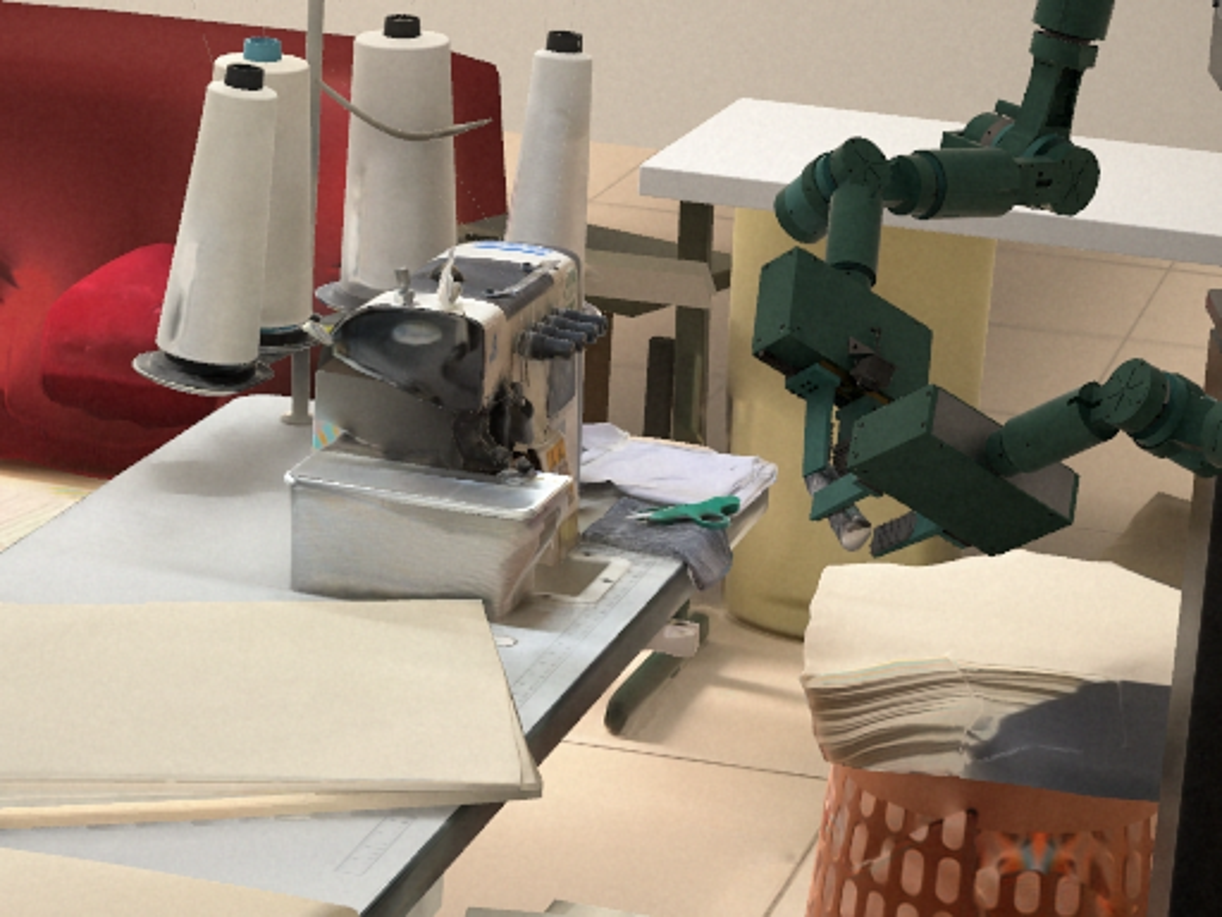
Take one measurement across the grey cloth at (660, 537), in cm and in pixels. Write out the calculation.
Real size ≈ 12.1 cm
Opposite edges: (604, 513), (730, 568)
Apparent size = √((730 - 604)² + (568 - 513)²) = 137 px
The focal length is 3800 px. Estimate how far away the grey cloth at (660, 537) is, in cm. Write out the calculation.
Distance from the camera = focal length · real size / apparent size = 3800 · 12.1 / 137 = 335.6 cm
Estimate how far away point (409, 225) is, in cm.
351.4
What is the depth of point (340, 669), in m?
2.875
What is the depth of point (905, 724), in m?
3.504
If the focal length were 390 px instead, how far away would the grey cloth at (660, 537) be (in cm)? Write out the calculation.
Distance from the camera = focal length · real size / apparent size = 390 · 12.1 / 137 = 34.4 cm
